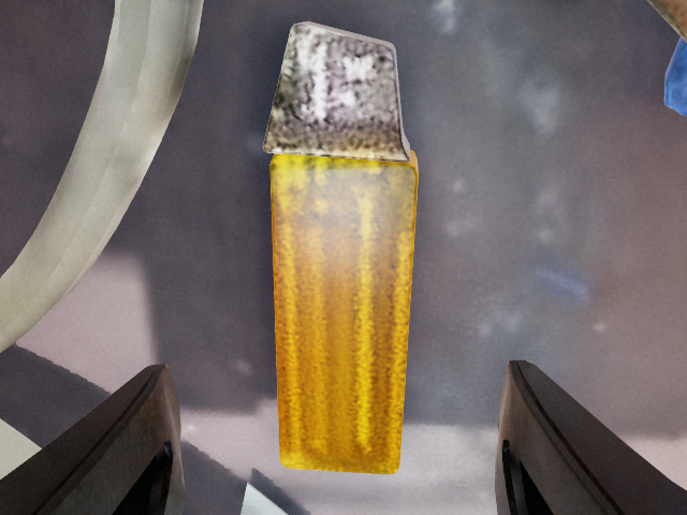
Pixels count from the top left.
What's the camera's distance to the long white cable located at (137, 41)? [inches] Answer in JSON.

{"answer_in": 2.4}

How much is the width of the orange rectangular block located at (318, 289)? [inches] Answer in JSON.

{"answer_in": 0.9}

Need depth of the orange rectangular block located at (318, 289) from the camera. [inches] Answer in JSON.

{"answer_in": 4.1}

